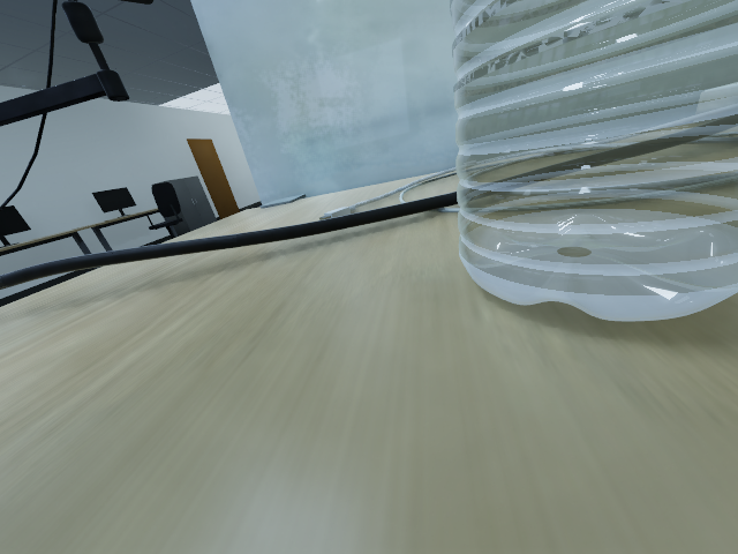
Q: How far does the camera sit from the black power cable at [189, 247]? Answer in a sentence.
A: The distance between the lens and the black power cable at [189, 247] is 15.5 centimetres.
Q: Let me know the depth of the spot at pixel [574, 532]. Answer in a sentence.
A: The spot at pixel [574, 532] has a depth from the camera of 3.3 centimetres.
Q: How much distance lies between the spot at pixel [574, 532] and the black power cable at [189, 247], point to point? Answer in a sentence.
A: The distance separating the spot at pixel [574, 532] and the black power cable at [189, 247] is roughly 18.7 centimetres.
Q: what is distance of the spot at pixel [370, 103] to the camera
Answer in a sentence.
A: The picture puts the spot at pixel [370, 103] at a depth of 37.8 centimetres.
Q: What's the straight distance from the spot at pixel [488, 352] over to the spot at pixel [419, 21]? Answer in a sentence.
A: The distance separating the spot at pixel [488, 352] and the spot at pixel [419, 21] is roughly 43.0 centimetres.
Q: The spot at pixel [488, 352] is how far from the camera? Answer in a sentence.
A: The camera is separated from the spot at pixel [488, 352] by 6.1 centimetres.
